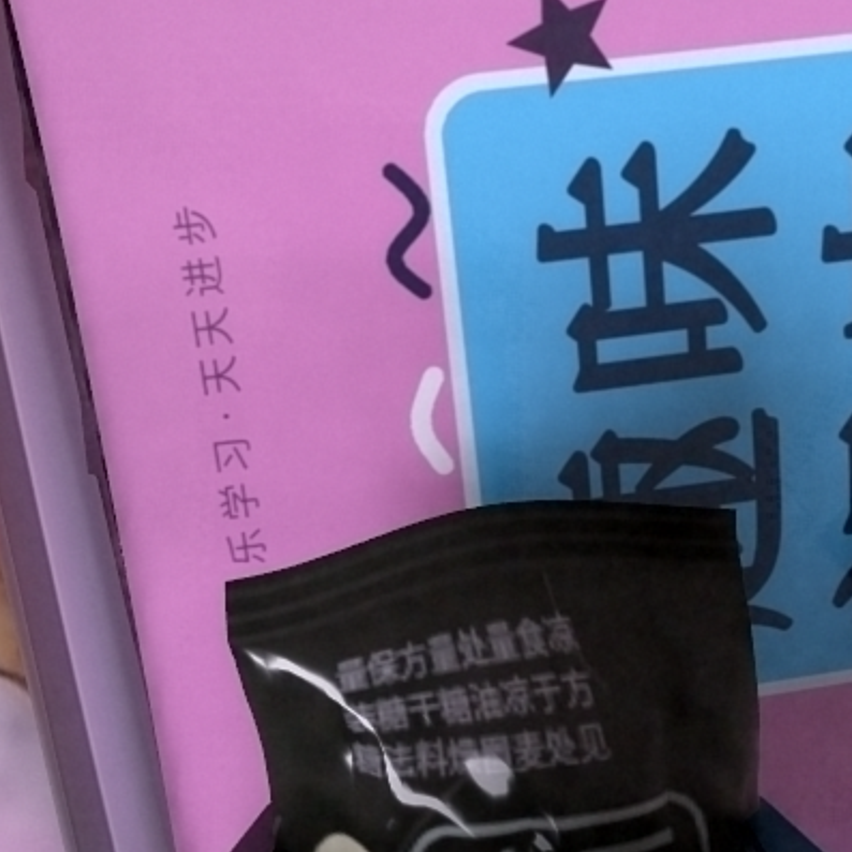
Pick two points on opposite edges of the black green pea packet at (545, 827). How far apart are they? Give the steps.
Real size ≈ 4.2 cm
Opposite edges: (272, 827), (744, 827)
Apparent size = 744 − 272 = 472 px
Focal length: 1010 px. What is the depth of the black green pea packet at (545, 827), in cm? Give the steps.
Depth = focal length × real size ÷ apparent size = 1010 × 4.2 ÷ 472 = 9.0 cm
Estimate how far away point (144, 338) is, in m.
0.16
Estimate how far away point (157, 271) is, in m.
0.16
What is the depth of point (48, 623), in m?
0.14
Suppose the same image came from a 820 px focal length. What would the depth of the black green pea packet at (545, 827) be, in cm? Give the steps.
Depth = focal length × real size ÷ apparent size = 820 × 4.2 ÷ 472 = 7.3 cm
